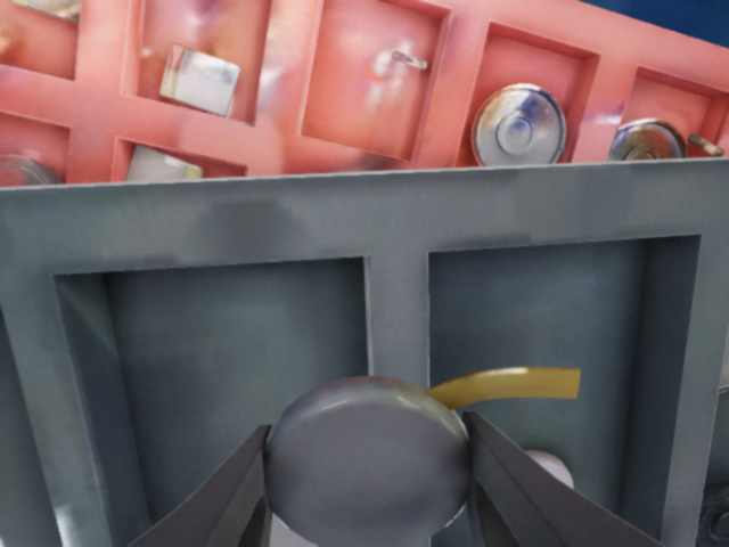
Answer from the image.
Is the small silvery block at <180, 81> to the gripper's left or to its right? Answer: Left.
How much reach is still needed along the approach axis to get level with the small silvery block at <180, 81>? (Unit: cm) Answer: Approx. 13.4 cm.
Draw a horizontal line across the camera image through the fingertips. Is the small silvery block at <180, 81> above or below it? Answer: Above.
